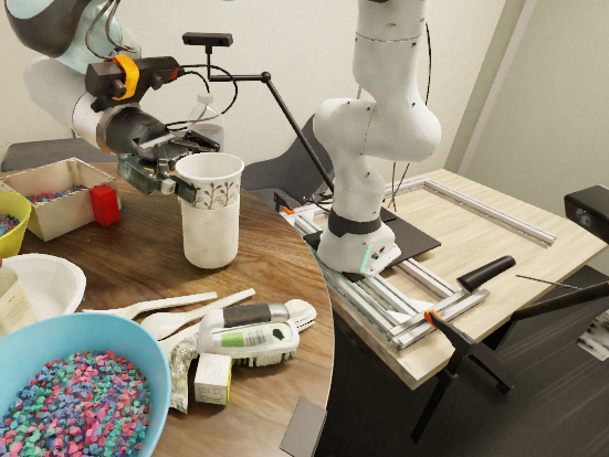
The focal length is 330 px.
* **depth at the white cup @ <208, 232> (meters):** 0.425
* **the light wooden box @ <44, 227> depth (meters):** 0.449
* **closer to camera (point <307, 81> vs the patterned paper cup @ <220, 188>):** patterned paper cup @ <220, 188>
